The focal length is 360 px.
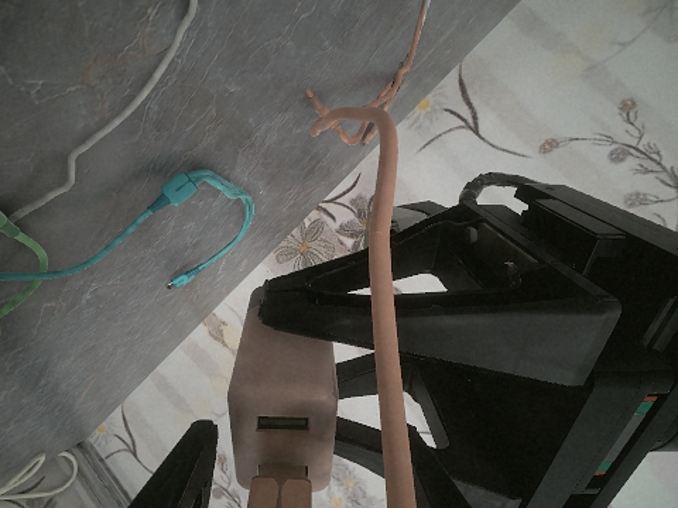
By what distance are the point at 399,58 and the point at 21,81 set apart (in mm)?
313

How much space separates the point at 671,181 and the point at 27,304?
0.72m

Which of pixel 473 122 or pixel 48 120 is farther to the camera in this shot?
pixel 473 122

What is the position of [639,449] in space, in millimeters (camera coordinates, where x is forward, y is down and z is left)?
(101, 50, -76)

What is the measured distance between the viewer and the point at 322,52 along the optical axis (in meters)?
0.25

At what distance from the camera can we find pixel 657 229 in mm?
97

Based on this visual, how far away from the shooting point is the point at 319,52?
245mm

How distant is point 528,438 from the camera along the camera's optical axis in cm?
10.5

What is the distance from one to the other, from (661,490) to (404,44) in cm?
65.8

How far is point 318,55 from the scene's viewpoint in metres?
0.25

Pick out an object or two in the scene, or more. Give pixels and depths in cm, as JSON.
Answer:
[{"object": "teal charging cable", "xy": [171, 191], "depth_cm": 21.4}, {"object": "white charging cable", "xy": [154, 78], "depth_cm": 15.7}, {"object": "power strip cord", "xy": [4, 497], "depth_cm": 52.1}, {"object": "pink plug", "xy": [276, 392], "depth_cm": 8.0}, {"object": "orange charging cable", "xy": [403, 487], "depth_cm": 4.5}]

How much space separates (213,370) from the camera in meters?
0.63

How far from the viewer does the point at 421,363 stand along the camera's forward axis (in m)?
0.15

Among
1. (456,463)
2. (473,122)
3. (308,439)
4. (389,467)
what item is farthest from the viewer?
(473,122)

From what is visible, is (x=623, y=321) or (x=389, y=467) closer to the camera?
(x=389, y=467)

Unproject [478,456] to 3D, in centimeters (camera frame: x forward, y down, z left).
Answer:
(11.5, 6.2, -4.2)

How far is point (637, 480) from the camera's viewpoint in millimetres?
534
